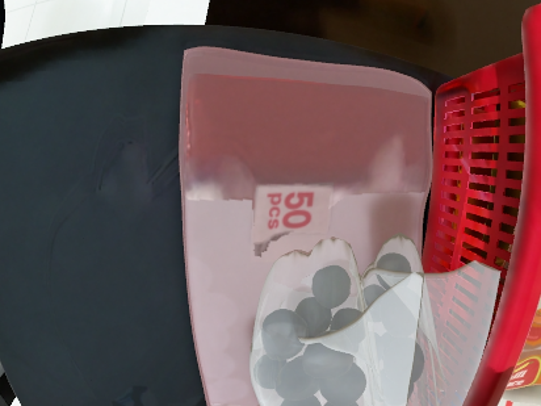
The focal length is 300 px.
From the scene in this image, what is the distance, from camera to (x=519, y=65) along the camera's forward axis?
93 mm

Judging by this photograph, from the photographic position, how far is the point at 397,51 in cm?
27.2

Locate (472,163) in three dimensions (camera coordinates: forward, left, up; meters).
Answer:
(0.134, -0.108, 0.024)

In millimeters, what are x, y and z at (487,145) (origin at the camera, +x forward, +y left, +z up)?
(120, -108, 32)

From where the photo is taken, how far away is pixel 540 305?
0.301 feet

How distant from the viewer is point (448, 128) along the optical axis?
0.591ft

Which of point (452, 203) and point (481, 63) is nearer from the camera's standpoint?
point (452, 203)

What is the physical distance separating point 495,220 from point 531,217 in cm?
3.9

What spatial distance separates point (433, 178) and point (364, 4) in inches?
8.47

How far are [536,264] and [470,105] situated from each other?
99mm

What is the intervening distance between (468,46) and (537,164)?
0.323m

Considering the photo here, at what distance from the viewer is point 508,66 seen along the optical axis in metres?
0.100

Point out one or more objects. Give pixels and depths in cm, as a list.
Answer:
- filled bag (302, 337): 11.8 cm

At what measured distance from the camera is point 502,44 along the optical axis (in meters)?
0.294

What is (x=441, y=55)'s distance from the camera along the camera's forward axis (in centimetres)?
28.1

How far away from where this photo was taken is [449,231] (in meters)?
0.155

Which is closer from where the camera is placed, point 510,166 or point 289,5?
point 510,166
